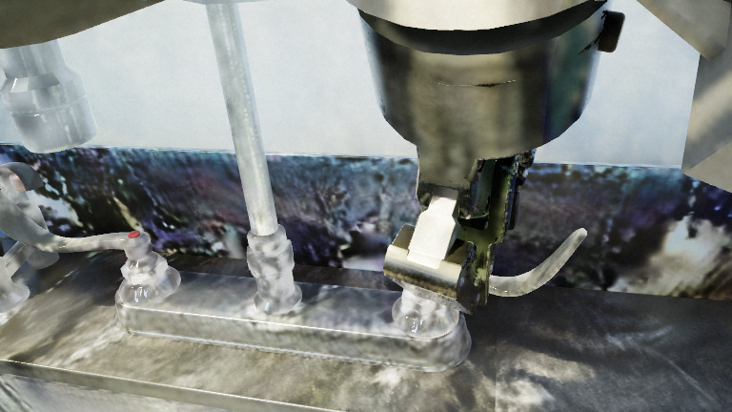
Tell me if the spot at pixel (440, 150) is beyond 10 centimetres from the camera. (yes/no)
yes

What's the z-distance of the spot at pixel (80, 196) from the camera, in cm? A rough figure will do. Digits only.
46

depth from camera for the spot at pixel (611, 150)
I need it in cm. A rough figure will do. Digits only.
35

Estimate how far from the lens the faucet handle at (11, 218) is. I need it in cm. A rough figure will do. Digits only.
36

How much distance lies between the spot at pixel (611, 150) and the faucet handle at (11, 218), point to point, in cm? A rough figure will do. Digits only.
41

does the spot at pixel (464, 175) sit further than 40 centimetres away from the lens
(yes/no)
no

Report the depth value at the spot at pixel (630, 239). I need it in cm. A rough figure will do. Digits only.
36

